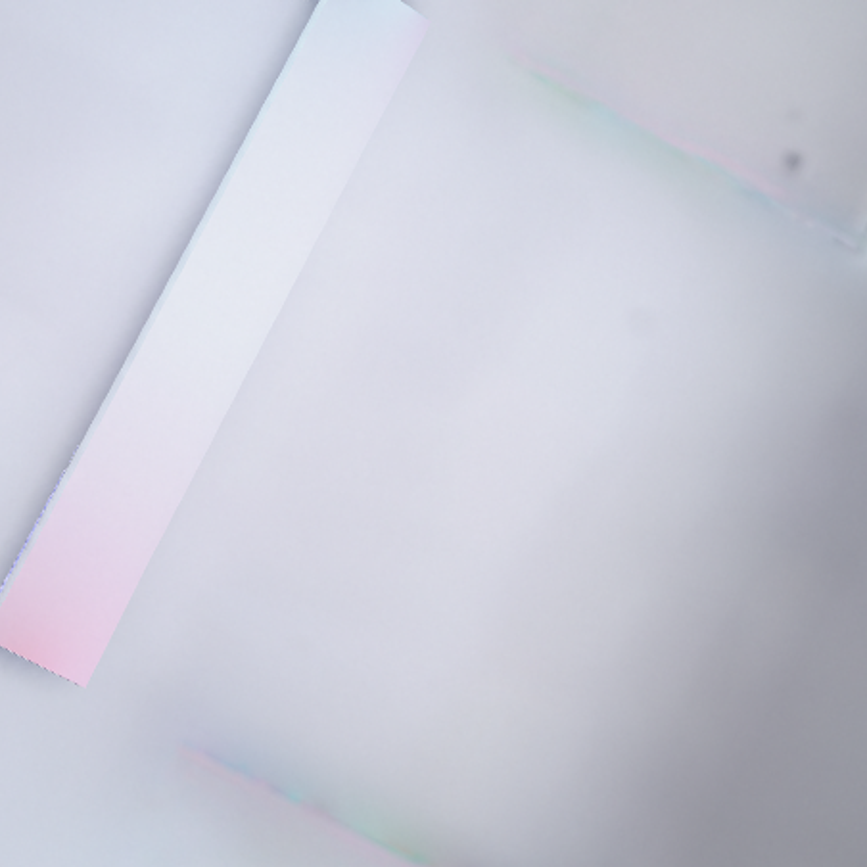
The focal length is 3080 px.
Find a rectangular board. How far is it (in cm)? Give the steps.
Location: (288, 150)
Edges: (157, 301), (256, 353)
Span in pixels = √((256 - 157)² + (353 - 301)²) = 112 px
Actual span ≈ 3.9 cm
Distance = focal length · actual span / span in pixels = 3080 · 3.9 / 112 = 107.2 cm
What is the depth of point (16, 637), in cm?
99.8
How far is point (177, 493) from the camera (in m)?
1.015
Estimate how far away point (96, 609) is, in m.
1.008
